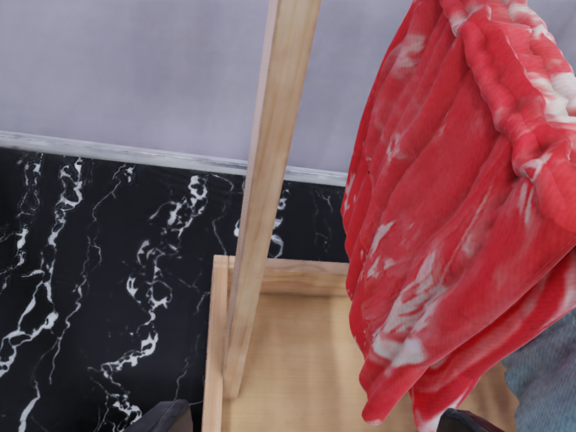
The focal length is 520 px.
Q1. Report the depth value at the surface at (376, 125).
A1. It's roughly 0.427 m from the lens.

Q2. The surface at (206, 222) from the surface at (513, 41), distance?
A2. That's roughly 0.466 m.

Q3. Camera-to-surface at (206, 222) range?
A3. I'd say 0.664 m.

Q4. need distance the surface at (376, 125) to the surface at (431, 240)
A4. I'd say 0.163 m.

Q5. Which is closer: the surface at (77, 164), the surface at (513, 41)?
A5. Should be the surface at (513, 41).

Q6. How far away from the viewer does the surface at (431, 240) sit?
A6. About 0.290 m.

